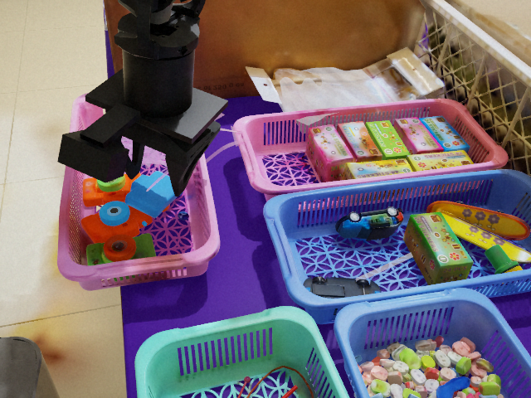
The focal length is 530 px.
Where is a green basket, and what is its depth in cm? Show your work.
Pixel: (158, 354)
Opposite edges: (137, 351), (328, 351)
Apparent size = 328 - 137 = 191 px
Actual size: about 13.4 cm
Distance = focal length * actual size / apparent size = 530 * 13.4 / 191 = 37.2 cm
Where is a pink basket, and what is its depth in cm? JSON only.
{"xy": [147, 269], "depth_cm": 42.9}
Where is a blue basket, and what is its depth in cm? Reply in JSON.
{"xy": [471, 322], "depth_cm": 42.8}
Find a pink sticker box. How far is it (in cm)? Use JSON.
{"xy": [331, 150], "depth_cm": 57.1}
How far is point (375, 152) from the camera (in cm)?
57.4
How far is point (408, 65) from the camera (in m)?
0.69
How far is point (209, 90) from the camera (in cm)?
69.0
